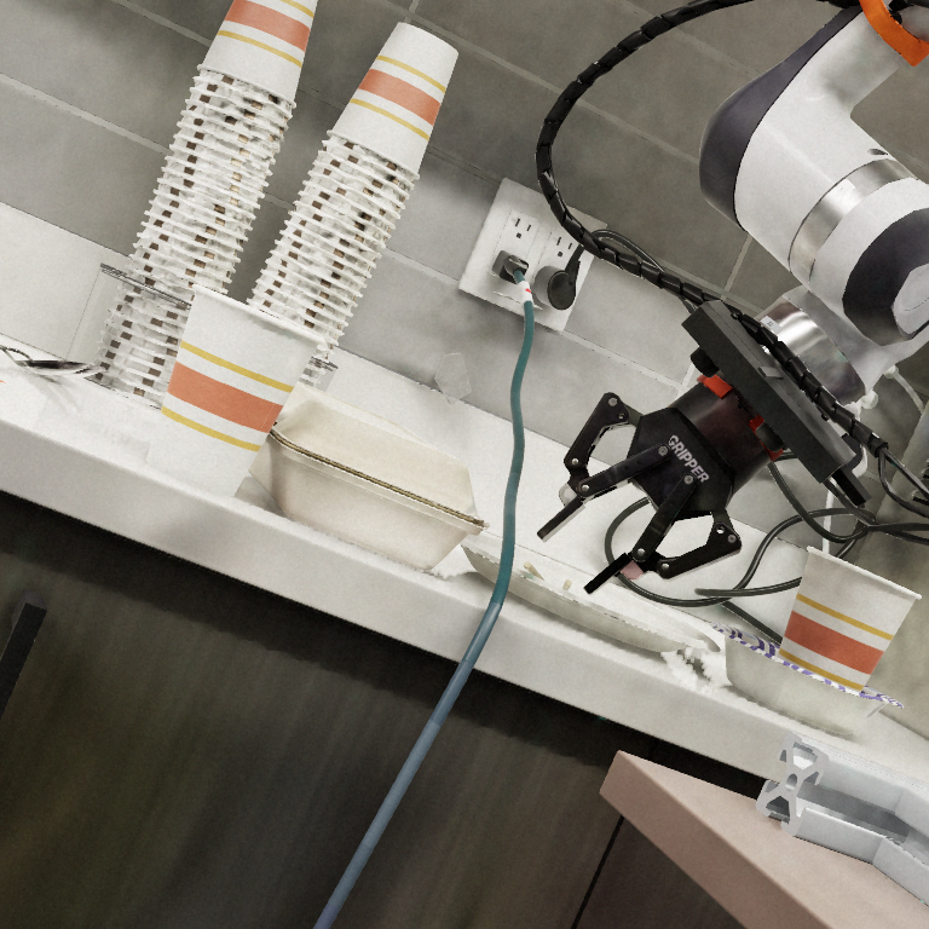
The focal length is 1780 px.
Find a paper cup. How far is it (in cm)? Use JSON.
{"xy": [261, 352], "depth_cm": 108.2}
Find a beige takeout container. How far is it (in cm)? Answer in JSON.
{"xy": [396, 498], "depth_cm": 112.7}
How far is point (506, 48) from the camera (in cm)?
168.1
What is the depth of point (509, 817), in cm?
116.5
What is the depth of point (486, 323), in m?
1.718
